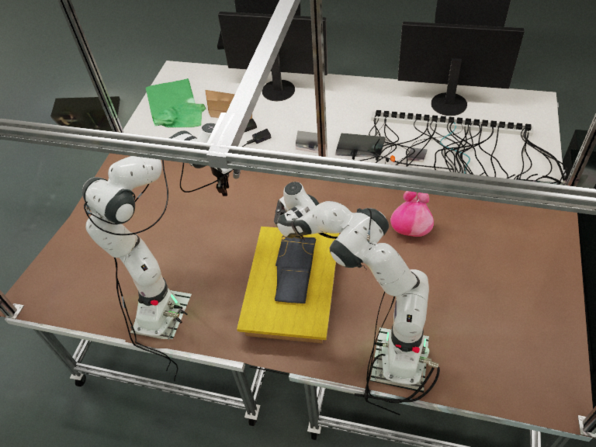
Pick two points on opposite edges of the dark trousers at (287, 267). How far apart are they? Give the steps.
True size: about 15.5 cm
Endpoints: (275, 265), (310, 271)
Size in pixels = sqrt((310 - 275)^2 + (271 - 265)^2) = 36 px
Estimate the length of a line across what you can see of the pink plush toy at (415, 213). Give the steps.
True size: about 17.4 cm
Endpoints: (394, 211), (433, 216)
Size in pixels = sqrt((433 - 394)^2 + (216 - 211)^2) = 39 px
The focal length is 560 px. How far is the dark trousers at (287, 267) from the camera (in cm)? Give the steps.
Depth = focal length * true size / size in pixels = 560 * 15.5 / 36 = 241.1 cm
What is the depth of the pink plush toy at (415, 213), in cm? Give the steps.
Depth = focal length * true size / size in pixels = 560 * 17.4 / 39 = 249.8 cm
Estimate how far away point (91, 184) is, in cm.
193.7
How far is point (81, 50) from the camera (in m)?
2.712
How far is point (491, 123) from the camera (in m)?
2.999
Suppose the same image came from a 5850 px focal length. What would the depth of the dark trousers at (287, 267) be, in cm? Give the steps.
Depth = focal length * true size / size in pixels = 5850 * 15.5 / 36 = 2518.8 cm
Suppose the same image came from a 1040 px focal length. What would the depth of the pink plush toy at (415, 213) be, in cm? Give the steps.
Depth = focal length * true size / size in pixels = 1040 * 17.4 / 39 = 464.0 cm
